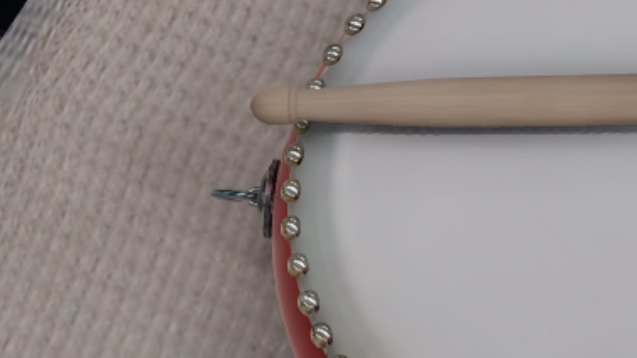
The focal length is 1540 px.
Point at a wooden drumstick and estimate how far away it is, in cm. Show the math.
Position in the image: (368, 106)
Edge pixels: (595, 73), (596, 123)
Size in pixels = sqrt((596 - 595)**2 + (123 - 73)**2) = 50 px
Physical size ~ 1.7 cm
Distance = focal length * physical size / size in pixels = 1540 * 1.7 / 50 = 52.4 cm
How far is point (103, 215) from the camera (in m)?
0.667
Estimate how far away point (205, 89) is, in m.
0.682
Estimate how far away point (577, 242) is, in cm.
51.0
